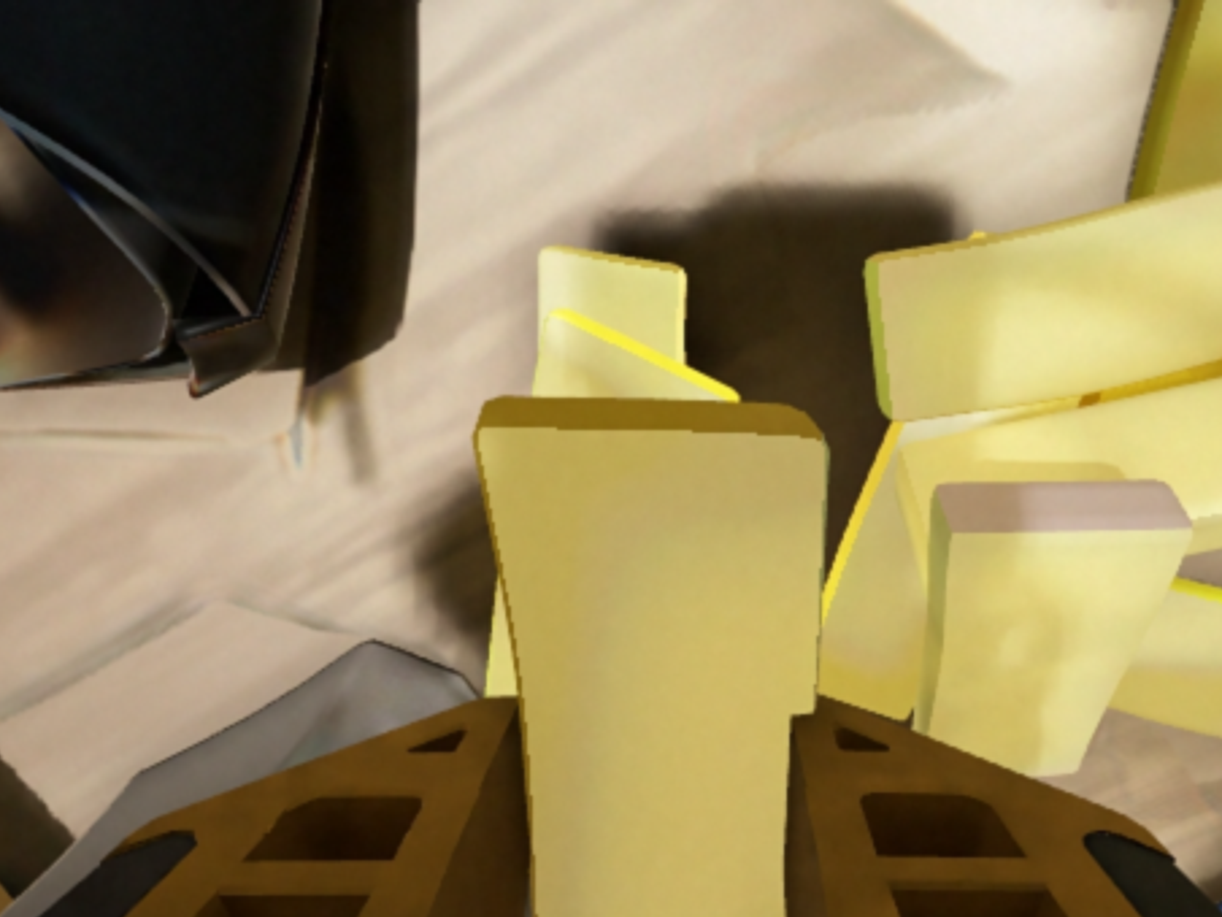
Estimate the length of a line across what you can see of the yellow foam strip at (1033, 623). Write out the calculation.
Physical size ≈ 3.2 cm
Opposite edges: (927, 615), (1146, 633)
Size in the image = √((1146 - 927)² + (633 - 615)²) = 220 px
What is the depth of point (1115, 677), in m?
0.140
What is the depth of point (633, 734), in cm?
8.5
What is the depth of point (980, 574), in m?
0.109
